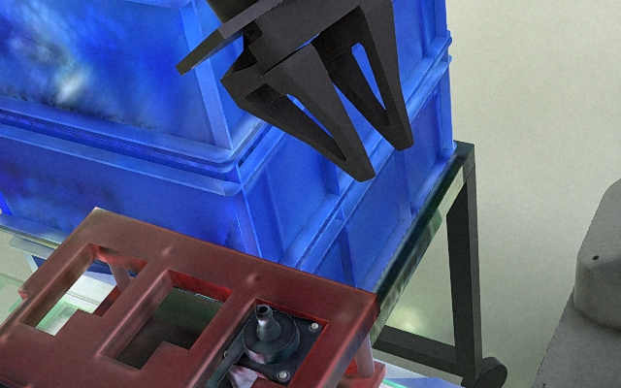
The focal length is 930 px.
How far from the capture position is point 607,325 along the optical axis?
1410 mm

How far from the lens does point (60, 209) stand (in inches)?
36.42

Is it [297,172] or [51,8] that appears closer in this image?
[51,8]

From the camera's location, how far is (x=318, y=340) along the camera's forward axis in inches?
19.25

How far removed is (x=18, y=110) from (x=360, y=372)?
0.432 m

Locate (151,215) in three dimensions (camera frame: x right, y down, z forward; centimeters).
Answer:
(-14.6, 2.0, 85.1)

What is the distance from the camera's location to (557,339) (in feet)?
4.613

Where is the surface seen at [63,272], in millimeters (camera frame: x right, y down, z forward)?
(-148, 47, 557)

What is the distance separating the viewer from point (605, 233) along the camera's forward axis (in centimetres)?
138.6

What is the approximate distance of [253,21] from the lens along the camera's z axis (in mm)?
423

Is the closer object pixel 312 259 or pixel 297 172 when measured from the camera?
pixel 297 172

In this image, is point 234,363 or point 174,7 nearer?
point 234,363

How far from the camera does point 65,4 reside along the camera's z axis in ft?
2.309

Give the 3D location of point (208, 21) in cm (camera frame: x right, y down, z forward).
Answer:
(-7.5, -12.7, 68.2)

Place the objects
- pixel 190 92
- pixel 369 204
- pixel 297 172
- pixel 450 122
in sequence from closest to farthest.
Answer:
pixel 190 92, pixel 297 172, pixel 369 204, pixel 450 122

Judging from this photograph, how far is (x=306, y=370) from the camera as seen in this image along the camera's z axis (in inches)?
18.75

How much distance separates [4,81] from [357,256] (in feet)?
1.412

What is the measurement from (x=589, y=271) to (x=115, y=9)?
90.6 cm

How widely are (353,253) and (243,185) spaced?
0.307m

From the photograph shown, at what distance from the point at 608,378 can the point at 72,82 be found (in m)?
0.926

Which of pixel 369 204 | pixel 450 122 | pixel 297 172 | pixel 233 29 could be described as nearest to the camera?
pixel 233 29

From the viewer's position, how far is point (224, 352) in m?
0.491

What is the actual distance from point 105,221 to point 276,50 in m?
0.214
